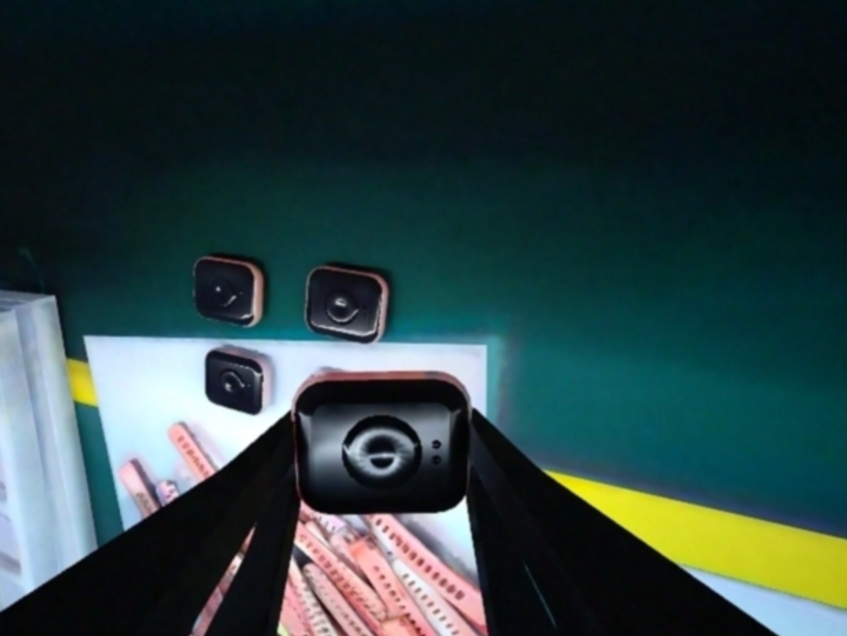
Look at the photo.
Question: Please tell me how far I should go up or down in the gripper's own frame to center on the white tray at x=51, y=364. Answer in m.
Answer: 0.091 meters down.

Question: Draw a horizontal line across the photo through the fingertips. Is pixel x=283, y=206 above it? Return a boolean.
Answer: True.

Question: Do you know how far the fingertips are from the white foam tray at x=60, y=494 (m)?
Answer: 0.335 meters.

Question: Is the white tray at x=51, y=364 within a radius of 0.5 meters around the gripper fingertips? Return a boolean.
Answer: True

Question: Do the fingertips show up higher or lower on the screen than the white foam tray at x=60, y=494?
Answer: Higher.

